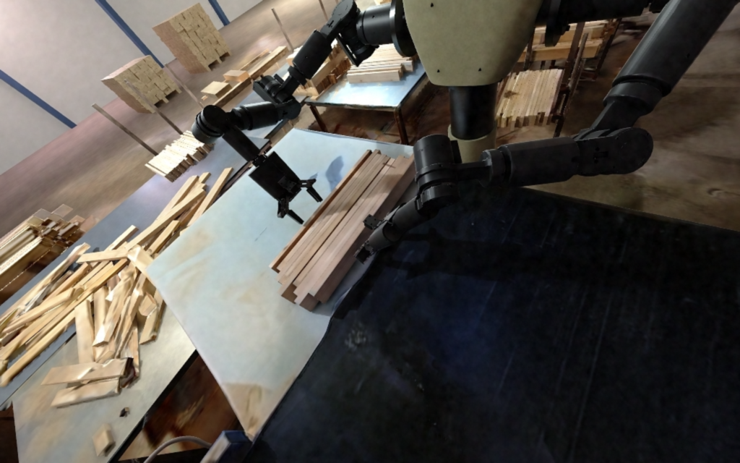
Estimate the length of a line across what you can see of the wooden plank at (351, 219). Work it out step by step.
Actual size ≈ 52.0 cm
Endpoints: (295, 294), (401, 155)
Size in the image = √((401 − 295)² + (294 − 155)²) = 175 px
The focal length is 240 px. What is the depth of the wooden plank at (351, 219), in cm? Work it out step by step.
Distance from the camera = focal length × actual size ÷ size in the image = 240 × 52.0 ÷ 175 = 71.3 cm
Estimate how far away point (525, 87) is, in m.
1.530
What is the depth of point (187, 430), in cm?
150.4
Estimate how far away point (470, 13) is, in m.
0.520
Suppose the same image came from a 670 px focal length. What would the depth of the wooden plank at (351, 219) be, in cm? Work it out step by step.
Distance from the camera = focal length × actual size ÷ size in the image = 670 × 52.0 ÷ 175 = 199.1 cm
